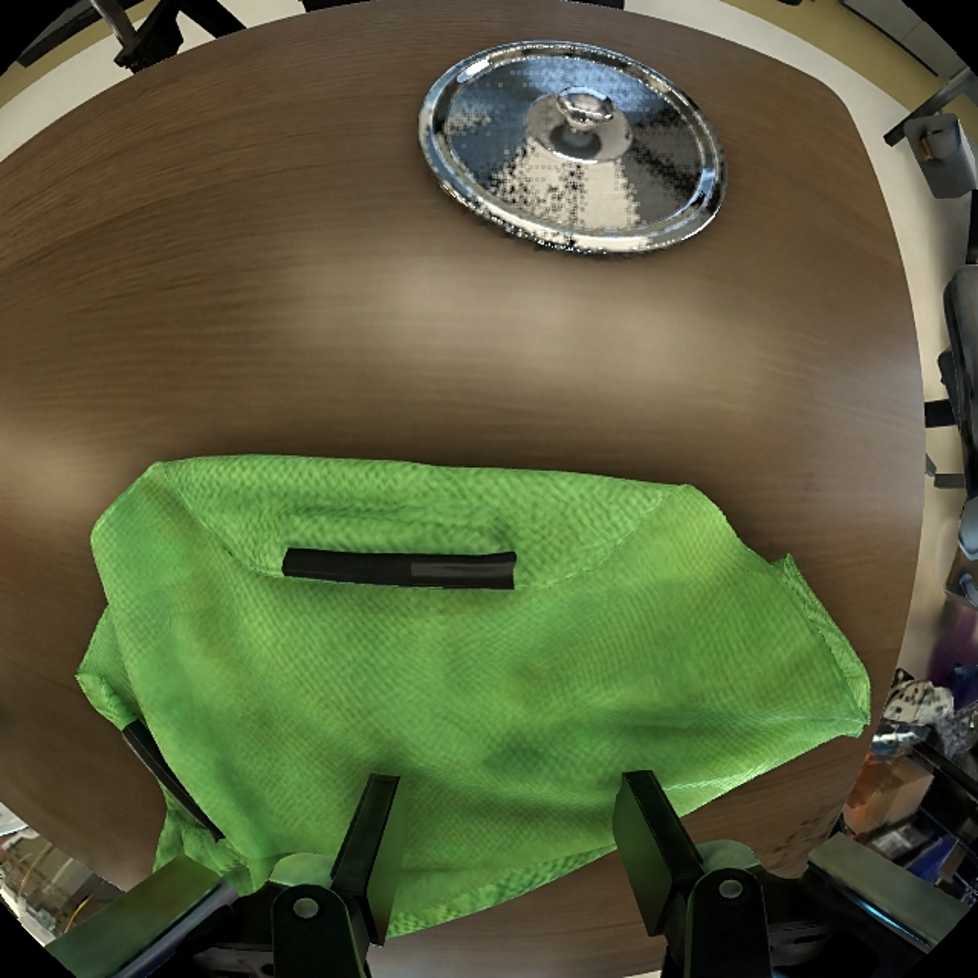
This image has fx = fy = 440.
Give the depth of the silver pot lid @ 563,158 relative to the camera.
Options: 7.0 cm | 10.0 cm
10.0 cm
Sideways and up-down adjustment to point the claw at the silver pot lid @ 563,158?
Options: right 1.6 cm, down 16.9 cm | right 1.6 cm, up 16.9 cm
right 1.6 cm, up 16.9 cm
